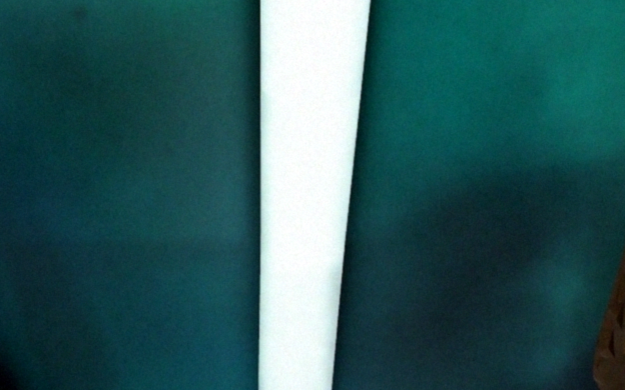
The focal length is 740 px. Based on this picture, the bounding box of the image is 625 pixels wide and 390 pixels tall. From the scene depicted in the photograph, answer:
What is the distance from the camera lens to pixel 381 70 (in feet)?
0.340

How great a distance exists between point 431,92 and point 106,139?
0.048 metres

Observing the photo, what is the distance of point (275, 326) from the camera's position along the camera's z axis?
114mm

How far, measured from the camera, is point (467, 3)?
99 mm

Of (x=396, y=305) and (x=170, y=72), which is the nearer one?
(x=170, y=72)

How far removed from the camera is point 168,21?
0.327ft

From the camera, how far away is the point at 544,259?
4.75 inches

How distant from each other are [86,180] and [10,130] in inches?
0.51

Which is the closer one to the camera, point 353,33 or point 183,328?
point 353,33

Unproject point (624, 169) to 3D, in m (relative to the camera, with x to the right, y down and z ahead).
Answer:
(0.047, -0.004, 0.112)

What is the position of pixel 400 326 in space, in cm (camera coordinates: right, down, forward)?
(1.5, 2.3, 12.8)

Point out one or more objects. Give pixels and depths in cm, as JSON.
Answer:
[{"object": "white cable", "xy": [307, 224], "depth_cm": 10.3}]

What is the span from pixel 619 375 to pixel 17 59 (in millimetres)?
90

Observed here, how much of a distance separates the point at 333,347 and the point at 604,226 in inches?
1.86

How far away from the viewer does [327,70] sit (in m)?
0.092

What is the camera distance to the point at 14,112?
0.350ft

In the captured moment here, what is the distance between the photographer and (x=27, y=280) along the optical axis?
0.123m
